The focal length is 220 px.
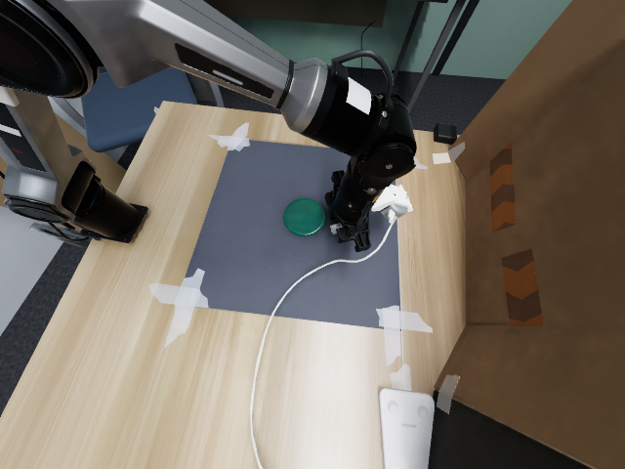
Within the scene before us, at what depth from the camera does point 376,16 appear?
1430mm

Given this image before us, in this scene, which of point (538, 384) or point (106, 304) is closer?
point (538, 384)

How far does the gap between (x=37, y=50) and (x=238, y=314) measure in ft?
1.198

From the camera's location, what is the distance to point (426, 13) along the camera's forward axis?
57.52 inches

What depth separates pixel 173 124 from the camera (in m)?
0.553

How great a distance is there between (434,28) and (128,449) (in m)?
2.394

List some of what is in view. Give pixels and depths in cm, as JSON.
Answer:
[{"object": "green round disc", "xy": [302, 214], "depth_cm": 46.4}]

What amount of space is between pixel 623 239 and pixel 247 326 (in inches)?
18.81

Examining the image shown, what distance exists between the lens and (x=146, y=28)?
128mm

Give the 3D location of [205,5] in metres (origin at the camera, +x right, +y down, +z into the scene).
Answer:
(-0.069, -0.149, 0.143)

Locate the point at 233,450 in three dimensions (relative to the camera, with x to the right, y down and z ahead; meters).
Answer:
(-0.115, 0.316, 0.323)

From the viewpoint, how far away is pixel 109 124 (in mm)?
912

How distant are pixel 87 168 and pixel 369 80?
6.422ft

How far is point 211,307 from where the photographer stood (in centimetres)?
39.5

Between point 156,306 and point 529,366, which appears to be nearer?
point 529,366

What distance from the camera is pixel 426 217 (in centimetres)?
48.0

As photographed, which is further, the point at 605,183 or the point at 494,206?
the point at 494,206

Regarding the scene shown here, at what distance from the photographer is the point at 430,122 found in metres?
1.591
